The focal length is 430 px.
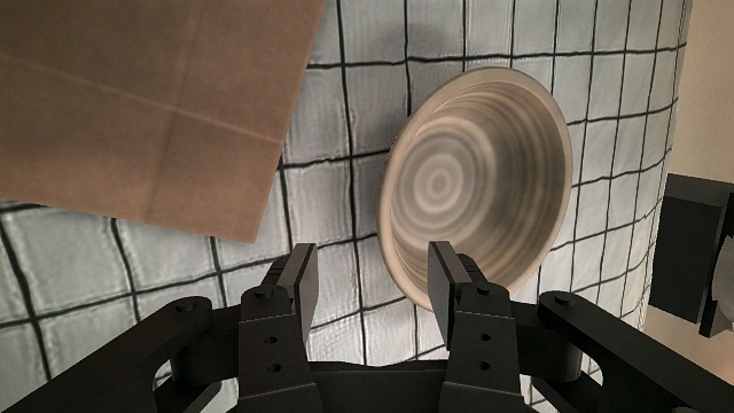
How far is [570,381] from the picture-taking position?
10.6 cm

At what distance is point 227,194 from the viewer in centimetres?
19.7

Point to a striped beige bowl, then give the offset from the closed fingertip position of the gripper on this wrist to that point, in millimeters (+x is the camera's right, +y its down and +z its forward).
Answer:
(493,195), offset (80, -31, 123)

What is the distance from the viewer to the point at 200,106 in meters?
0.184

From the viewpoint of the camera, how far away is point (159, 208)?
0.610 feet

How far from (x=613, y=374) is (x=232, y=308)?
91mm

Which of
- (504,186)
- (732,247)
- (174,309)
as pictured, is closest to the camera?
(174,309)

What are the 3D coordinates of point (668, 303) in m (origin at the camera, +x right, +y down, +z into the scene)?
(0.363, 0.117, 0.513)

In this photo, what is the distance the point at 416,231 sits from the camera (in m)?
0.261

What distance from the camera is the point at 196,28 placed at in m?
0.177

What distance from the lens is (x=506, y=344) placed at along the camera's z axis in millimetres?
80

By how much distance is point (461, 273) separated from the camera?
0.125 meters

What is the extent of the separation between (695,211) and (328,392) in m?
0.544

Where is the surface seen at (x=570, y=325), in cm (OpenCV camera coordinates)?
(4.6, 2.7, 9.6)

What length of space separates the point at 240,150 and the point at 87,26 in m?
0.072

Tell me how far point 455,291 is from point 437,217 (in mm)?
148

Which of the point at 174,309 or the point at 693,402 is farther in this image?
the point at 174,309

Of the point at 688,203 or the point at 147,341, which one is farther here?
the point at 688,203
